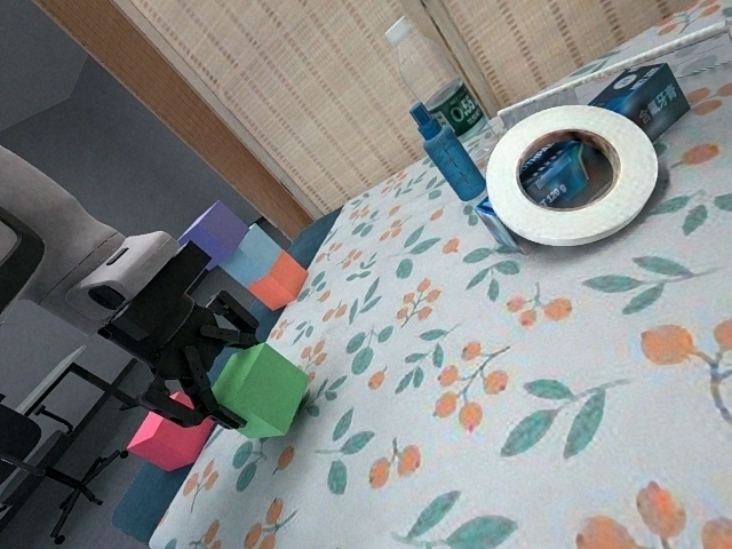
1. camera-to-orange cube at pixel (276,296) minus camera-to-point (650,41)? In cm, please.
21.2
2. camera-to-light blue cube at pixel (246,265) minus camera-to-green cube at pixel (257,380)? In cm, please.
27.5
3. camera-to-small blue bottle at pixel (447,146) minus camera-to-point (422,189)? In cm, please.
-18.2
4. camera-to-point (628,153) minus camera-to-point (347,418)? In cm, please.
-6.3
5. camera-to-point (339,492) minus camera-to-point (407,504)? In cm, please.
5.0
